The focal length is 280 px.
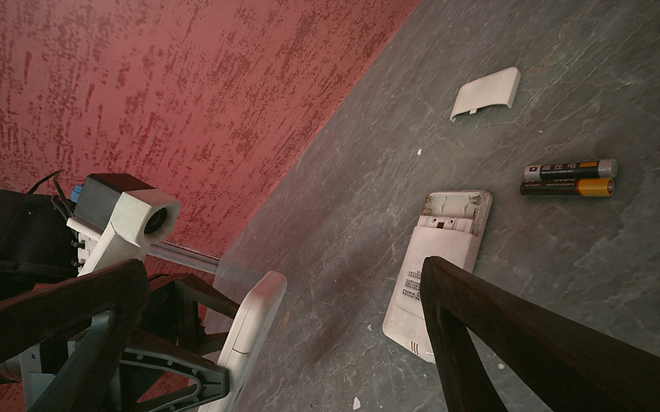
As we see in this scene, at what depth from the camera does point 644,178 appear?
0.478ft

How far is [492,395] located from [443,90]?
1.002 ft

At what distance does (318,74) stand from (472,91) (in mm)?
347

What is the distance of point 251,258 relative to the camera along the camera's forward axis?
601 mm

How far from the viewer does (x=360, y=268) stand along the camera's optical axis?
11.75 inches

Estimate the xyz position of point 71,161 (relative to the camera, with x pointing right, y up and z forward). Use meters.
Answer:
(-0.555, 0.095, 0.606)

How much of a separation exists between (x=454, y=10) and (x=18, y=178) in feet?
2.978

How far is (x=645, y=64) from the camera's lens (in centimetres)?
16.5

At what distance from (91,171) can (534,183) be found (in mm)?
800

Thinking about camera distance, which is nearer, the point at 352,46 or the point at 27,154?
the point at 352,46

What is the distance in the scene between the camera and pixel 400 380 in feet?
0.689

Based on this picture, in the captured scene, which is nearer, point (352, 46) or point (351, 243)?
point (351, 243)

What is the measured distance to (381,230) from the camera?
0.973ft

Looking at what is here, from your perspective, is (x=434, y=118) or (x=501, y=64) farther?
(x=434, y=118)

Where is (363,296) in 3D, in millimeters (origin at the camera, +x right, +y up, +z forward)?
(33, -89, 278)

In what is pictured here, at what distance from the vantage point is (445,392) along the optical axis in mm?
75

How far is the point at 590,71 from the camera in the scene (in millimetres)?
189
